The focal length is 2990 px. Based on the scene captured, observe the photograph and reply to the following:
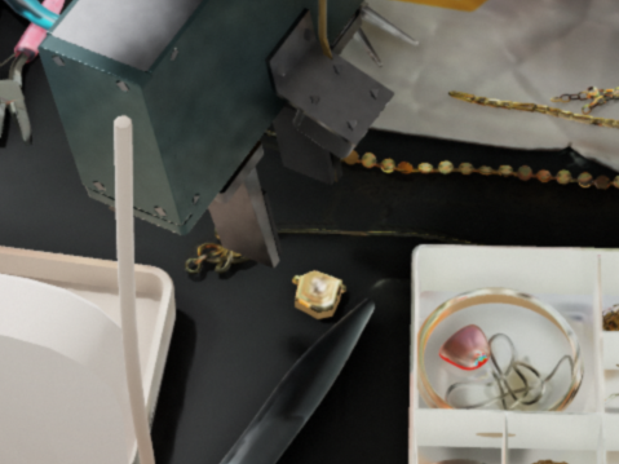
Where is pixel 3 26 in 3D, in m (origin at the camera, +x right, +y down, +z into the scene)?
(-0.130, -0.088, 1.272)

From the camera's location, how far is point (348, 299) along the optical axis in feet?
3.95

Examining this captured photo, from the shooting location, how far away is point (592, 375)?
46.48 inches

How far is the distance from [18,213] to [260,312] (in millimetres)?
110

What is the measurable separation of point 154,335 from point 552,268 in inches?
6.33

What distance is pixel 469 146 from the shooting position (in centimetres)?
124.5

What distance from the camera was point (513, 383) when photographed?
1.18m

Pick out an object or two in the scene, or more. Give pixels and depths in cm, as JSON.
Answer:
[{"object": "octagonal gold pendant", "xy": [314, 303], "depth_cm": 119.5}, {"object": "pink pendant", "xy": [474, 348], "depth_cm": 118.0}, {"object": "gold bangle", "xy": [432, 401], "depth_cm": 116.1}]

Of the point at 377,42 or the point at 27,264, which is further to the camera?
the point at 377,42

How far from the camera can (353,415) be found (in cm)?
117.4

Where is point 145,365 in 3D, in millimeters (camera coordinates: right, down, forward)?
(-65, 52, 1177)

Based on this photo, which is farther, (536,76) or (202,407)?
(536,76)

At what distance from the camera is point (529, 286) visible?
1.20 m

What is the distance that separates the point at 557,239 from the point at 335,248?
91mm

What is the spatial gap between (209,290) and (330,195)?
67 mm

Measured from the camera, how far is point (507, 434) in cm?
113.5

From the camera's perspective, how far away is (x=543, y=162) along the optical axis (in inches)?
48.85

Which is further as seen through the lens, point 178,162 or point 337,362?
point 337,362
